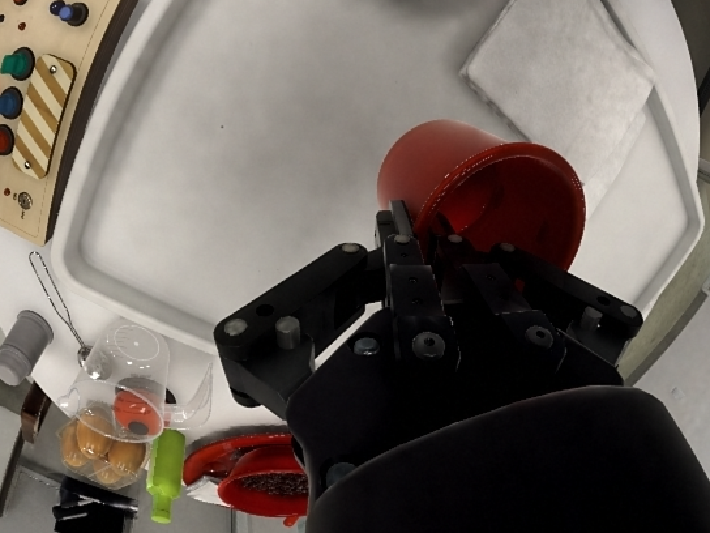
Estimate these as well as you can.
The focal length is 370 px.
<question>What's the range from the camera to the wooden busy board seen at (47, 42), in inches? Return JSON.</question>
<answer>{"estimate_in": 5.3}</answer>
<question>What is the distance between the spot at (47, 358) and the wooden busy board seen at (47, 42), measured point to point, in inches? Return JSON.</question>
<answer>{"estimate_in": 12.4}</answer>
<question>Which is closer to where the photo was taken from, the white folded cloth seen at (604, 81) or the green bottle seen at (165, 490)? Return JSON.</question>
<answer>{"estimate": "white folded cloth"}</answer>
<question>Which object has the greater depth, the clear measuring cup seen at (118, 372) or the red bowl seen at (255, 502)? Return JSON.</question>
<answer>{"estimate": "red bowl"}</answer>
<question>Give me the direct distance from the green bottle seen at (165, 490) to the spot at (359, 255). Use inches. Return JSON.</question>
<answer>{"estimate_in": 14.4}</answer>
